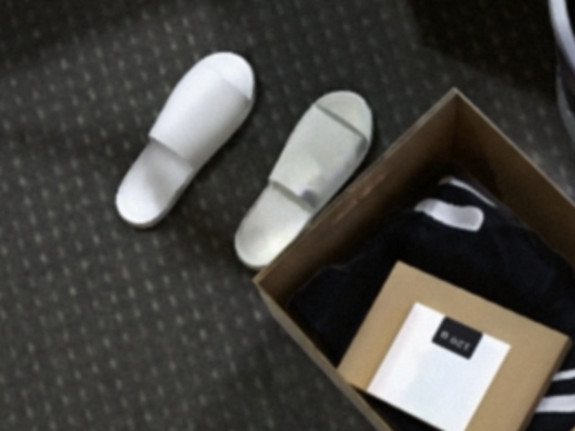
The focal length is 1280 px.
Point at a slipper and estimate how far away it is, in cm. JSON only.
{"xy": [324, 133], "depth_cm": 166.3}
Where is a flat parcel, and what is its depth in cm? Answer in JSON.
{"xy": [480, 355], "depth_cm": 149.5}
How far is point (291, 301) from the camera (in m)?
1.562
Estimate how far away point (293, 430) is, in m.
1.686
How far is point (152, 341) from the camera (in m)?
1.728
